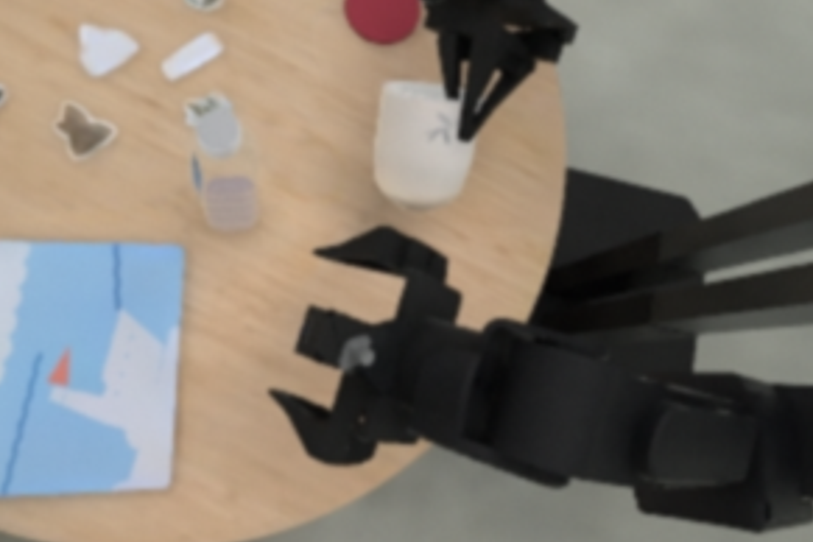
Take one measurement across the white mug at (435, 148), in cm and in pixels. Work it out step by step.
True size ~ 8.2 cm
Edges: (374, 140), (472, 153)
Size in the image = sqrt((472 - 374)**2 + (153 - 140)**2) = 99 px
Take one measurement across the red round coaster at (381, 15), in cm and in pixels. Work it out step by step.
True size ~ 9.2 cm
Edges: (343, 8), (421, 8)
Size in the image = 421 - 343 = 78 px
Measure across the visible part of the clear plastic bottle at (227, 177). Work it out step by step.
True size ~ 5.5 cm
Edges: (190, 177), (259, 177)
Size in the image = 259 - 190 = 69 px
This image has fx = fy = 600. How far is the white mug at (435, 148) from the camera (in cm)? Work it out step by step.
Distance = focal length * true size / size in the image = 600 * 8.2 / 99 = 49.7 cm
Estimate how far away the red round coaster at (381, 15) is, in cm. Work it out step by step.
Distance = focal length * true size / size in the image = 600 * 9.2 / 78 = 70.8 cm
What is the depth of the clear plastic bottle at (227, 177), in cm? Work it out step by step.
Distance = focal length * true size / size in the image = 600 * 5.5 / 69 = 47.8 cm
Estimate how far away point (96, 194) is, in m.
0.65
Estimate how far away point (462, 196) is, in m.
0.69
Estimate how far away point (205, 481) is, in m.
0.62
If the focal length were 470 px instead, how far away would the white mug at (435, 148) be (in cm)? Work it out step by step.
Distance = focal length * true size / size in the image = 470 * 8.2 / 99 = 38.9 cm
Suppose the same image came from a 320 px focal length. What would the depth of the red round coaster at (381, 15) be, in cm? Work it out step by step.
Distance = focal length * true size / size in the image = 320 * 9.2 / 78 = 37.7 cm
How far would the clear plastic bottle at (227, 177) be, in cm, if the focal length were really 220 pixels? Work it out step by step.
Distance = focal length * true size / size in the image = 220 * 5.5 / 69 = 17.5 cm
